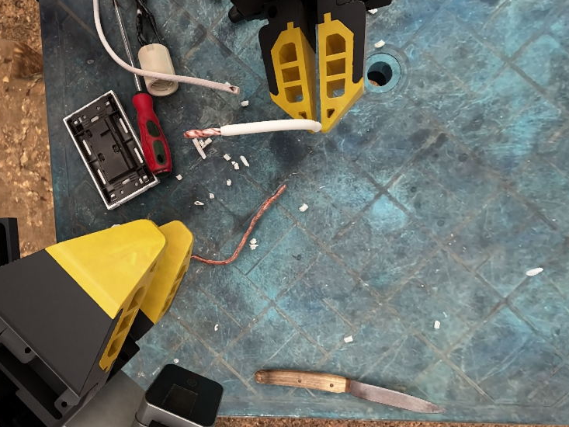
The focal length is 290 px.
Could you estimate how far the short white insulated wire at (250, 128) is from the camera? 6.5 inches
Is the gap between the camera and the bare twisted copper wire at (234, 256) smaller than 5.8 inches? True or false? false
Give me the range from the camera to the switch plate at (102, 116). 13.3 inches
The point at (36, 312) or the knife at (404, 403), farther from camera? the knife at (404, 403)
Find the distance between the cream lamp socket at (150, 56) and the camera. 12.5 inches
What's the 3D distance the cream lamp socket at (150, 56) to the point at (77, 175)? 6.6 inches
